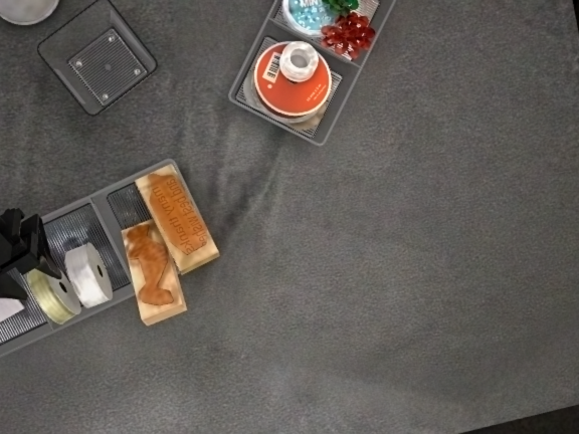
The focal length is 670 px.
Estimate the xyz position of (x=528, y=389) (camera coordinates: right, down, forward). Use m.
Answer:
(0.338, 0.244, 0.943)

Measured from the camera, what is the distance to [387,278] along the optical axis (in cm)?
90.8

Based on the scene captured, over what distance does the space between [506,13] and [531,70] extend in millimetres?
85

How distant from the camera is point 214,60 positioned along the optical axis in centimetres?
86.0

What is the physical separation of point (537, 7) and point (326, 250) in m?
0.438

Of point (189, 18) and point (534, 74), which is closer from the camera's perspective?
point (189, 18)

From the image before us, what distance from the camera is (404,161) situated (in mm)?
899

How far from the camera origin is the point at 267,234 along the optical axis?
885mm

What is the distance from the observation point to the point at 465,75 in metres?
0.900

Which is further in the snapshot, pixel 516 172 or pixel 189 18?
pixel 516 172

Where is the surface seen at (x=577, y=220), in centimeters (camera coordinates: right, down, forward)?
(40.4, 0.5, 93.4)

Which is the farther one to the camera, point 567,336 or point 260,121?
point 567,336

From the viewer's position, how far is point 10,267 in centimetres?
63.5

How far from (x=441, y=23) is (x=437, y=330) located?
41.7 cm

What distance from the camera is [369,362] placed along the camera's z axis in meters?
0.913

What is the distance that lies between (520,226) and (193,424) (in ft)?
1.714

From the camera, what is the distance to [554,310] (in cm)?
94.0
